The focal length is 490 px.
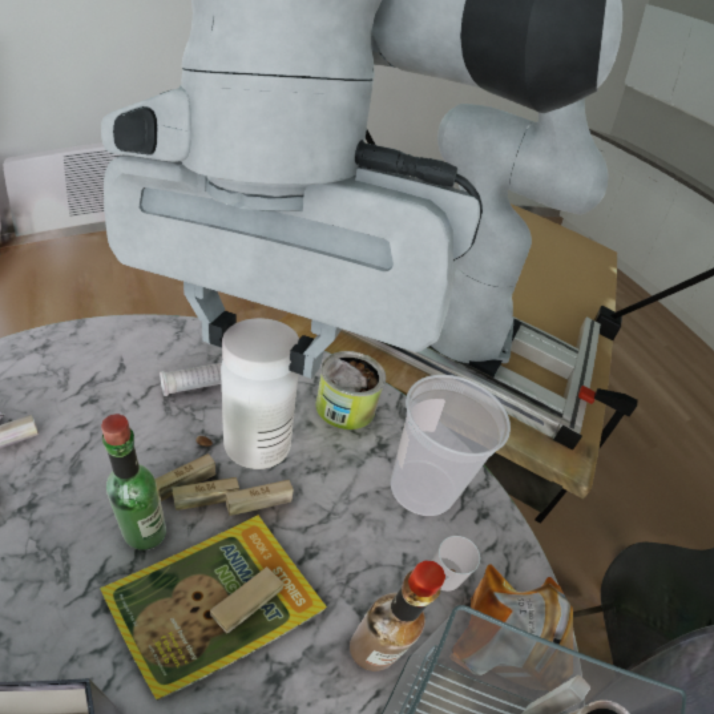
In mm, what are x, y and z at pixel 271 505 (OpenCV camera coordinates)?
(-95, 168, 525)

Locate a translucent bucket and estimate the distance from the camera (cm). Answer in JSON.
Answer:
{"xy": [430, 443], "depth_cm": 47.4}

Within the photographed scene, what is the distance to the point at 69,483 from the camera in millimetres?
486

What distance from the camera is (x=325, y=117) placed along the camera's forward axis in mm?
180

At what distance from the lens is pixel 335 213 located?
0.211 metres

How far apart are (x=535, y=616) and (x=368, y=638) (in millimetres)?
166

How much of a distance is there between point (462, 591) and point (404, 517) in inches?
4.37

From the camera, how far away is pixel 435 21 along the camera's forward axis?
0.187 meters

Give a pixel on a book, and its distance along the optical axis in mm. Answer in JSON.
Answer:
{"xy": [197, 649], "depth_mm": 374}

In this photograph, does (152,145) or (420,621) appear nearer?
(152,145)

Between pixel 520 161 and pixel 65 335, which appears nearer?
pixel 520 161

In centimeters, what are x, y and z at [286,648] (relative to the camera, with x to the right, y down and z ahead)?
(-6.3, 27.6, 40.2)

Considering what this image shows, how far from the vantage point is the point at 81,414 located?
568 mm

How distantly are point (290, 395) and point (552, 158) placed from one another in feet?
1.623

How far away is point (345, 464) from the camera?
594 mm

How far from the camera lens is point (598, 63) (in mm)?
174

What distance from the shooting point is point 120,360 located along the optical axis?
659mm

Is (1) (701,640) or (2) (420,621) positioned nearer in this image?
(2) (420,621)

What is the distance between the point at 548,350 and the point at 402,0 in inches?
31.07

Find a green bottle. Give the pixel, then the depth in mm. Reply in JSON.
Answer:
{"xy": [141, 513], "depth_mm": 404}
